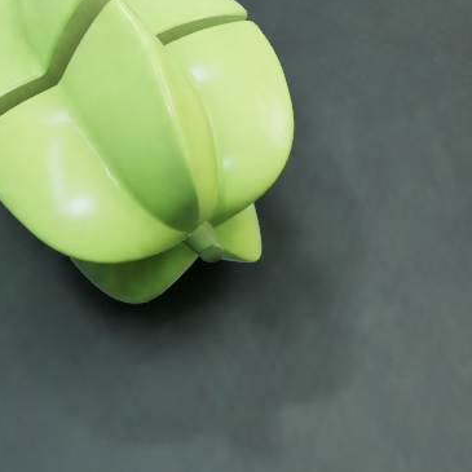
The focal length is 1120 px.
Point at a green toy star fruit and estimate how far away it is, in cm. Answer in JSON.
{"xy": [136, 136], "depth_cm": 15.6}
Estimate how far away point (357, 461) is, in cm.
16.8
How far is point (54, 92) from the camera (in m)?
0.166
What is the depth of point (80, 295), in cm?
18.1
